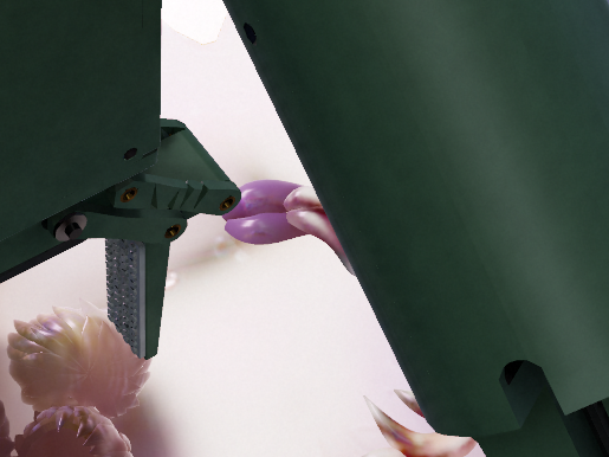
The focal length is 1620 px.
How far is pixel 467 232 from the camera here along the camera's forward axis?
28.1 centimetres

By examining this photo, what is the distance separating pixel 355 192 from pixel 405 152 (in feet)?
0.046

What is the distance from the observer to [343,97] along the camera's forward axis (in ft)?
0.924

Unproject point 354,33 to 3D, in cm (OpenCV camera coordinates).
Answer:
(0.8, -3.3, 27.6)

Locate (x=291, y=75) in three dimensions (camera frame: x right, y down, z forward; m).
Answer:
(-0.002, -0.027, 0.288)

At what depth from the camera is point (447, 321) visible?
0.288 metres

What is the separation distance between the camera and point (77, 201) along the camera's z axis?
1.458 feet

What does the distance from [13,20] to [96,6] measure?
0.077 ft

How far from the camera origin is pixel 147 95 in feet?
1.405

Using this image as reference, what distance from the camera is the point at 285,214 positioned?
0.794m

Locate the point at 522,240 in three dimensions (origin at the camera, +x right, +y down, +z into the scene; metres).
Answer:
(0.037, 0.002, 0.280)

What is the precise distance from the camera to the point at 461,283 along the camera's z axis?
0.284 m

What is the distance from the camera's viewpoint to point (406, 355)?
0.302 metres

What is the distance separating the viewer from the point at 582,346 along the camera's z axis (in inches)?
11.12
